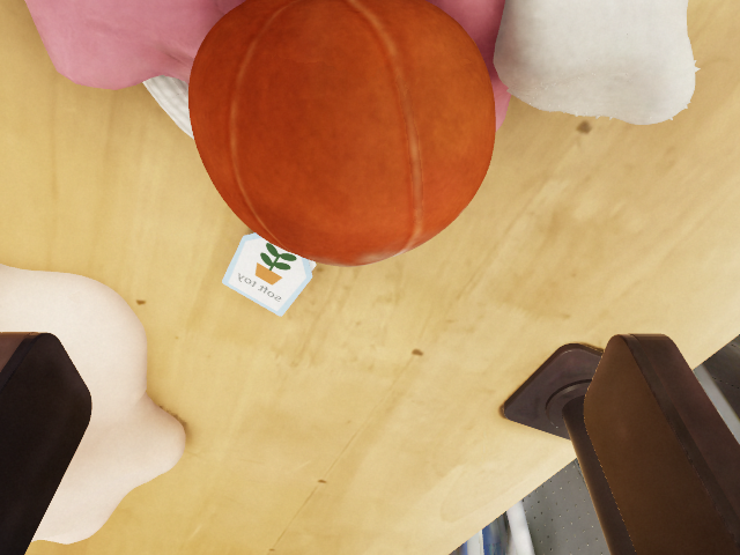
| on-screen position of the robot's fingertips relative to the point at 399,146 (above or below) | below |
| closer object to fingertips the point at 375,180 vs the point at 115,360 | the point at 375,180 |
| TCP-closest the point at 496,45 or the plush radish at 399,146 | the plush radish at 399,146 |
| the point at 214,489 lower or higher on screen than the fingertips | lower |
